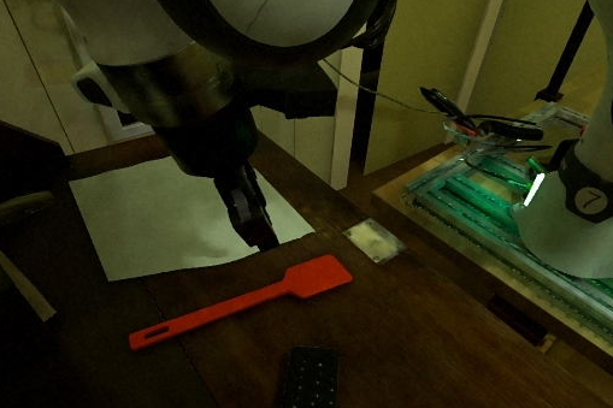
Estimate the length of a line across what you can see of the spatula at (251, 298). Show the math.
Actual size: about 26.3 cm
Edges: (130, 341), (343, 266)
Size in the image = sqrt((343 - 130)^2 + (341 - 266)^2) = 226 px
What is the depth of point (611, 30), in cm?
38.6
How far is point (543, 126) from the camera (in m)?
0.923
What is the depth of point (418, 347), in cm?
45.0
